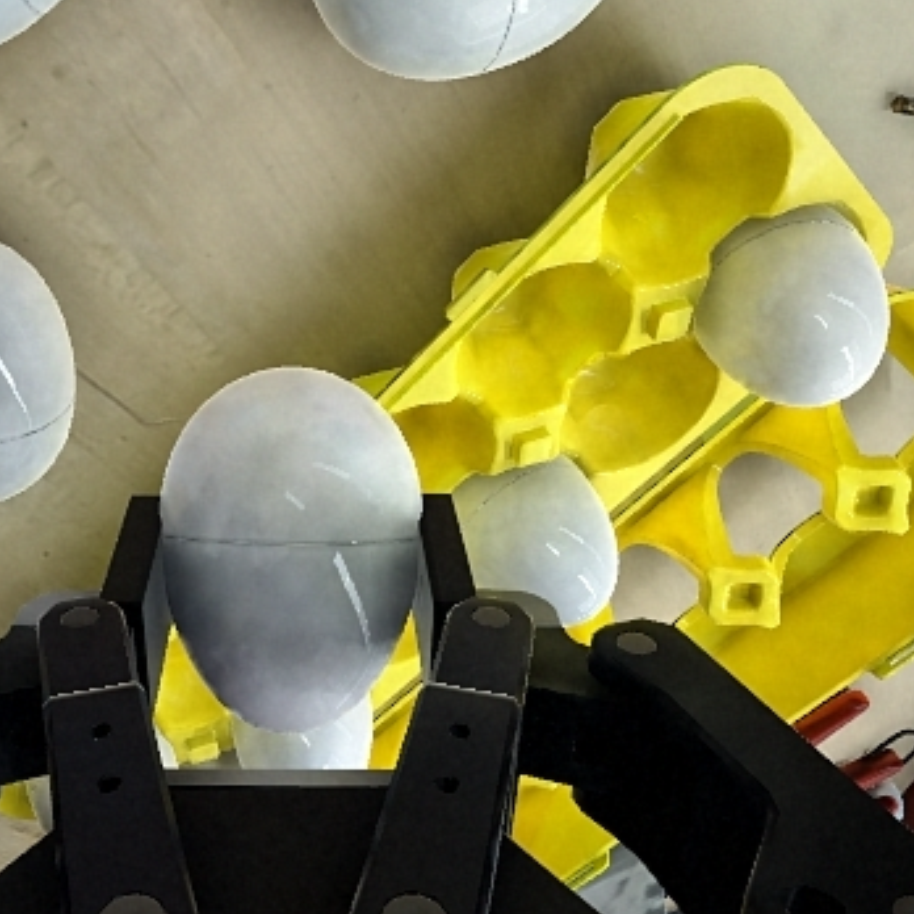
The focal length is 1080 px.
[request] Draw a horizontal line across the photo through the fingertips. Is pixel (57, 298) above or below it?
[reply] above
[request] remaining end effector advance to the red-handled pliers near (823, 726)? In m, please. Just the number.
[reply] 0.25
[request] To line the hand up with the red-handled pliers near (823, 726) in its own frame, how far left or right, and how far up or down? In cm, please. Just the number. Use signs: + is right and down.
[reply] +25, +24
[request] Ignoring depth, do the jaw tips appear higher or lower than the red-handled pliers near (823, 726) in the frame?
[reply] higher
